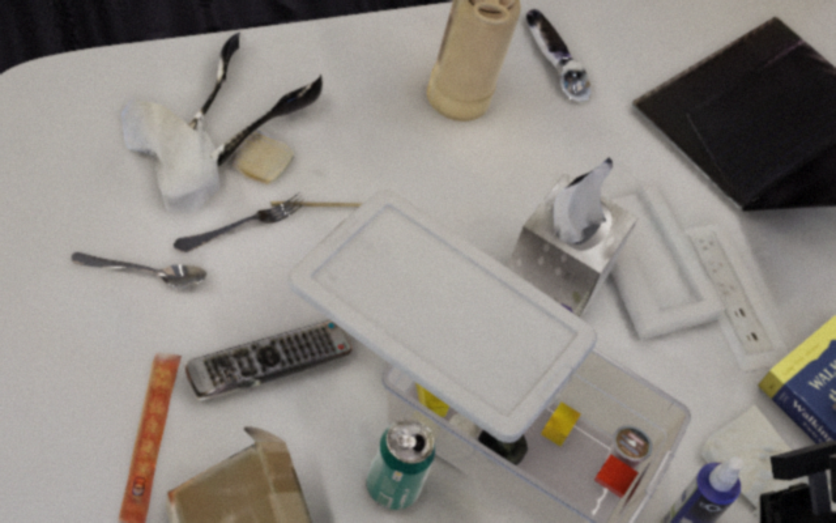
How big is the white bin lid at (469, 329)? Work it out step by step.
Real size: about 33.9 cm
Opposite edges: (329, 232), (560, 393)
Size in the image = sqrt((560 - 329)^2 + (393 - 232)^2) = 282 px
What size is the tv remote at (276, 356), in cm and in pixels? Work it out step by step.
Real size: about 20.7 cm
Opposite edges: (188, 382), (348, 336)
Size in the image = sqrt((348 - 188)^2 + (382 - 336)^2) = 166 px
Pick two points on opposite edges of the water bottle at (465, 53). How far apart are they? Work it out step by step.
Real size: about 9.0 cm
Opposite edges: (440, 46), (502, 65)
Size in the image = sqrt((502 - 440)^2 + (65 - 46)^2) = 65 px
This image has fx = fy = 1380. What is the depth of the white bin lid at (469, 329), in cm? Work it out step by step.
Distance = focal length * real size / size in the image = 1380 * 33.9 / 282 = 165.9 cm
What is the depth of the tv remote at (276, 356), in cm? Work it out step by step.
Distance = focal length * real size / size in the image = 1380 * 20.7 / 166 = 172.1 cm
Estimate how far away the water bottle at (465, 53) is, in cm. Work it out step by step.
Distance = focal length * real size / size in the image = 1380 * 9.0 / 65 = 191.1 cm
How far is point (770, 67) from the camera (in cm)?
212.5
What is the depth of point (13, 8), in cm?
290.6
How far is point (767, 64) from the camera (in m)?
2.13
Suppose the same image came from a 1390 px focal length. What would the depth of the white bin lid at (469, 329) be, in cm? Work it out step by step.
Distance = focal length * real size / size in the image = 1390 * 33.9 / 282 = 167.1 cm
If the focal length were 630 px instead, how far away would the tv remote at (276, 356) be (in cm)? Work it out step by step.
Distance = focal length * real size / size in the image = 630 * 20.7 / 166 = 78.6 cm
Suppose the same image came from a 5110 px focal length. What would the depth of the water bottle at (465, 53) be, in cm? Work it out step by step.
Distance = focal length * real size / size in the image = 5110 * 9.0 / 65 = 707.5 cm
